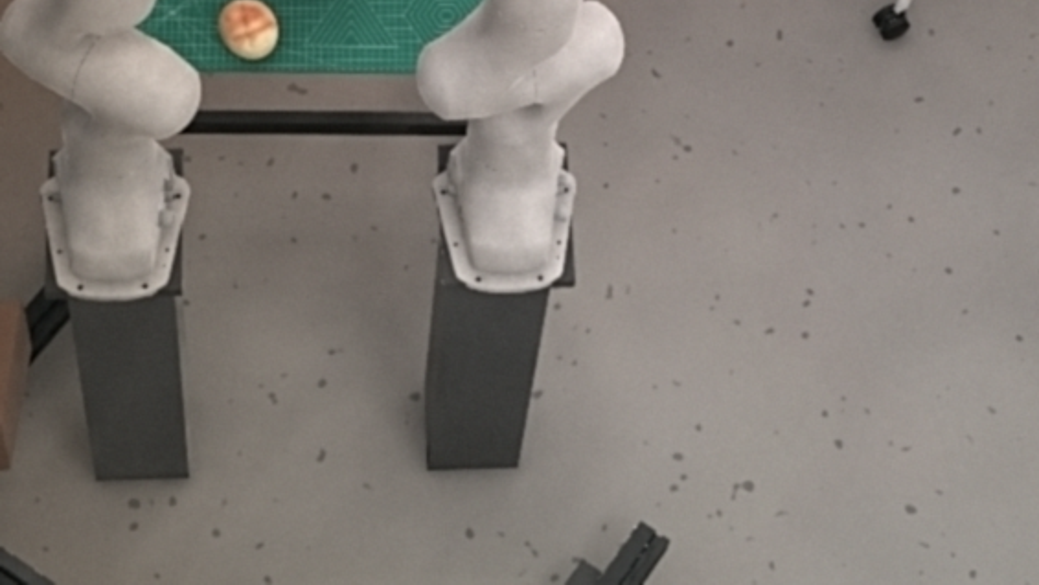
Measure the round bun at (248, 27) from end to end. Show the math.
True span ≈ 7.9 cm
Endpoints: (248, 0), (248, 58)
Span in the image = 58 - 0 = 58 px
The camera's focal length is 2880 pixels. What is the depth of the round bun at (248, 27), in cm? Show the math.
Distance from the camera = focal length × true span / span in the image = 2880 × 7.9 / 58 = 392.3 cm
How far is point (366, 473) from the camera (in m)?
4.424
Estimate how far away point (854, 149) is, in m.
4.816
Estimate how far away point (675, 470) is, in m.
4.490
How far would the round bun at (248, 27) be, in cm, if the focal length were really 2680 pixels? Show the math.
Distance from the camera = focal length × true span / span in the image = 2680 × 7.9 / 58 = 365.0 cm
